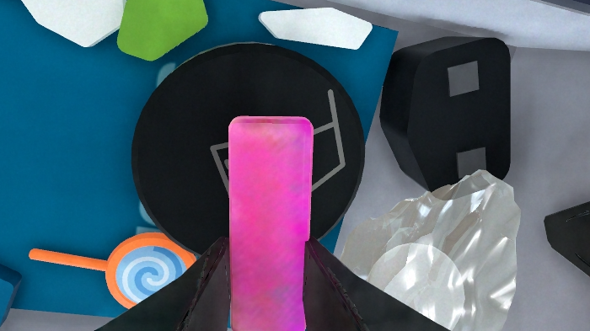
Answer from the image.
What advance is still needed to bring the fingertips level with the flat green polygon at (152, 15)? Roughly is fine.
About 3 inches.
In the left-right direction, how far is the flat white polygon at (324, 26) from the fingers? Roughly is fine.
Right: 1 inch.
How deep is the flat white polygon at (324, 26) relative to the fingertips, in the gripper's pointing direction? Roughly is fine.
About 3 inches.
I want to know the distance between the gripper fingertips and the black block. Roughly is fine.
About 4 inches.
so is the flat green polygon at (152, 15) left of the tool tip or what
Write 1 for yes and 0 for no.
1
